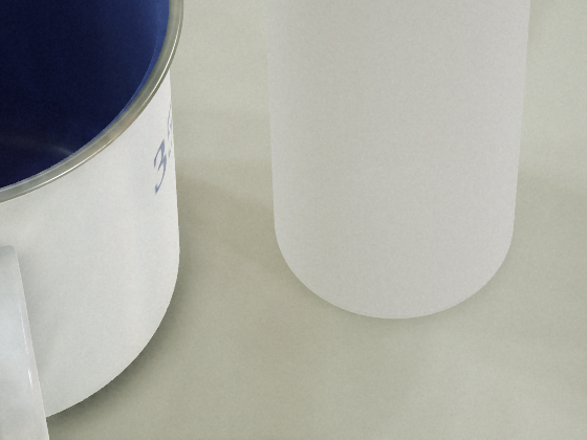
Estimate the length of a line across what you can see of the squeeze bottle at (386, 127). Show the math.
Physical size: about 5.1 cm
Edges: (270, 127), (520, 127)
Size in pixels = 520 - 270 = 250 px
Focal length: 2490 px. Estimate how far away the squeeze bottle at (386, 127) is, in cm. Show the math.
Distance = focal length * physical size / size in pixels = 2490 * 5.1 / 250 = 50.8 cm
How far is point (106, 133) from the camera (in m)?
0.46
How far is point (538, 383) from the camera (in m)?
0.53
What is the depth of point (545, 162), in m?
0.56
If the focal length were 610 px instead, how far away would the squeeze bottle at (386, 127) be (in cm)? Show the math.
Distance = focal length * physical size / size in pixels = 610 * 5.1 / 250 = 12.4 cm
